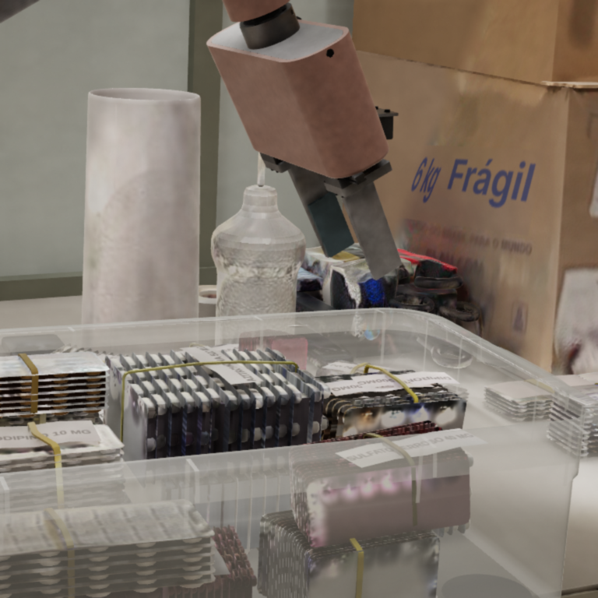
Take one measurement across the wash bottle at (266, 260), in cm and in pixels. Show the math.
Physical span ≈ 7.4 cm
Edge pixels: (214, 263), (304, 258)
Span in pixels = √((304 − 214)² + (263 − 258)²) = 90 px
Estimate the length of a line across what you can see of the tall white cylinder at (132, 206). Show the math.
Physical span ≈ 9.1 cm
Edge pixels: (85, 206), (199, 207)
Span in pixels = √((199 − 85)² + (207 − 206)²) = 114 px
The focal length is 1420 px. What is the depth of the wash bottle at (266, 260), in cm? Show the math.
Distance from the camera = focal length × physical span / span in pixels = 1420 × 7.4 / 90 = 116.8 cm
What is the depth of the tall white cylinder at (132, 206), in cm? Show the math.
Distance from the camera = focal length × physical span / span in pixels = 1420 × 9.1 / 114 = 113.4 cm
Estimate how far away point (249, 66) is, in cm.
90.7
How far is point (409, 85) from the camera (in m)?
1.34
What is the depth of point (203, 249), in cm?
148.5
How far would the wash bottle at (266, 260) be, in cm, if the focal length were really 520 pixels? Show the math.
Distance from the camera = focal length × physical span / span in pixels = 520 × 7.4 / 90 = 42.8 cm
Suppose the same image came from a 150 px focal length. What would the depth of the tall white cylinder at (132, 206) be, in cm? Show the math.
Distance from the camera = focal length × physical span / span in pixels = 150 × 9.1 / 114 = 12.0 cm
